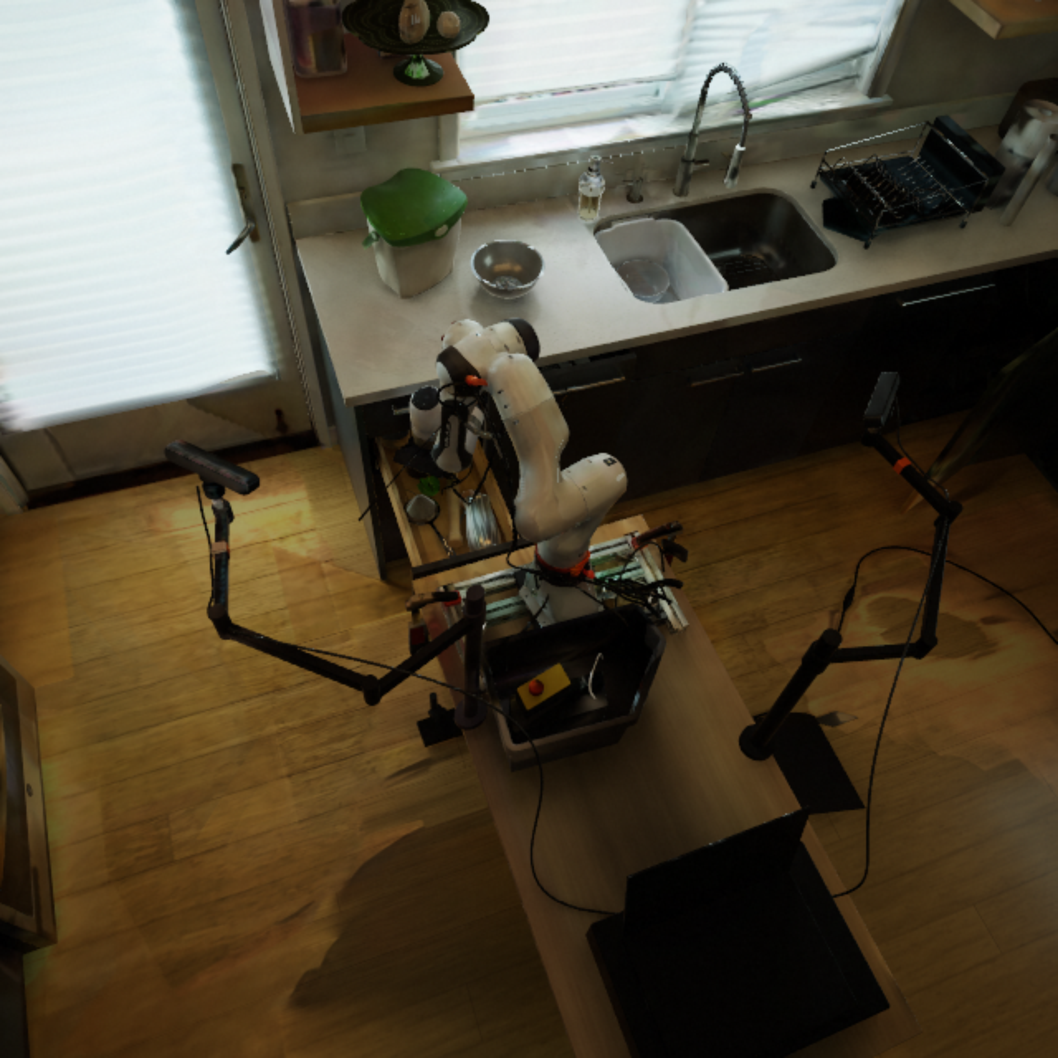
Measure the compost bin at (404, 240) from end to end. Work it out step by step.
Actual size: about 27.7 cm
Edge pixels: (388, 179), (446, 274)
Size in pixels = sqrt((446 - 388)^2 + (274 - 179)^2) = 111 px
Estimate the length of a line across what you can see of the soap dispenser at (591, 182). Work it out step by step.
Actual size: about 19.0 cm
Edge pixels: (582, 219), (599, 157)
Size in pixels = sqrt((599 - 582)^2 + (219 - 157)^2) = 64 px
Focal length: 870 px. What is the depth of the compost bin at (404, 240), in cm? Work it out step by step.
Depth = focal length * actual size / size in pixels = 870 * 27.7 / 111 = 217.1 cm
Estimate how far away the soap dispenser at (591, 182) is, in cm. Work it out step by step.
Depth = focal length * actual size / size in pixels = 870 * 19.0 / 64 = 258.3 cm
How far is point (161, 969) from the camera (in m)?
2.215
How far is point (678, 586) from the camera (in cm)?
195.0
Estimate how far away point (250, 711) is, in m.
2.611
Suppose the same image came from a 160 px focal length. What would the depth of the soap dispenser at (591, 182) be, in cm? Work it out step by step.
Depth = focal length * actual size / size in pixels = 160 * 19.0 / 64 = 47.5 cm
